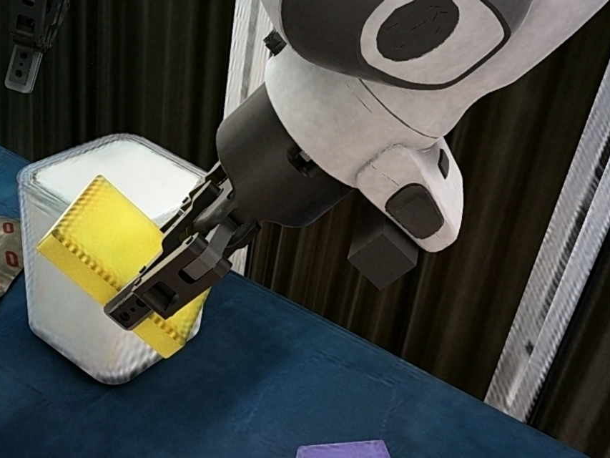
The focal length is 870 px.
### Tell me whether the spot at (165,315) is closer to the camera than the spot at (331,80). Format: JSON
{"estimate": false}

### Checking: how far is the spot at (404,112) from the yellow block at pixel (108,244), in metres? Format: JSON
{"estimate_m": 0.207}

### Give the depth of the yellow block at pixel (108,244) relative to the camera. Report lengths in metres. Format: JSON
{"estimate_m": 0.514}

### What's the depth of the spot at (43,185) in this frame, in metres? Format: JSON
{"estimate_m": 0.718}

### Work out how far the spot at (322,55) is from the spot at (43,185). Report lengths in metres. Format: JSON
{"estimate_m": 0.450}

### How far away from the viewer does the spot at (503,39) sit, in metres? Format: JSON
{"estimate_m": 0.349}

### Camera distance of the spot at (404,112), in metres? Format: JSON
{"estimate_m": 0.403}

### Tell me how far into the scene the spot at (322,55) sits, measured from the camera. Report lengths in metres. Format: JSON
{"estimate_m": 0.329}

